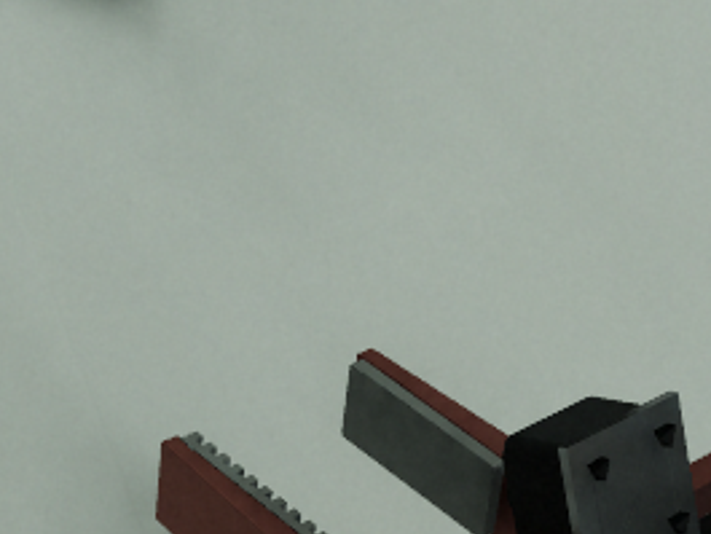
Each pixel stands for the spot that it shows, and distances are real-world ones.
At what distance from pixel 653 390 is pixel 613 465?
0.665 ft

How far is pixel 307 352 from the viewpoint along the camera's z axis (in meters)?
0.608

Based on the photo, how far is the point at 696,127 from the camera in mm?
692

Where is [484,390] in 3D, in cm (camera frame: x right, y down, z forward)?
(2.9, 2.8, 63.0)

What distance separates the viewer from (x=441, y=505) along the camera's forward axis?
534 mm

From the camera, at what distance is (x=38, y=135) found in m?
0.590

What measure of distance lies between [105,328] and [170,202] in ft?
0.116

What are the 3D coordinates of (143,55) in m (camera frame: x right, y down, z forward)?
(-0.047, -0.047, 0.611)

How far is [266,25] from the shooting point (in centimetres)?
63.1

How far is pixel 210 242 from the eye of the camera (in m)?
0.604

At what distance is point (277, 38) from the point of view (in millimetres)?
632

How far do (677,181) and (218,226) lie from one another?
13.3 centimetres

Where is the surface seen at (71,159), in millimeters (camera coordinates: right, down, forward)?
(-61, -23, 592)

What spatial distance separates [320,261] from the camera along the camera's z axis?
0.618 metres

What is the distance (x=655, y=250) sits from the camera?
0.671m
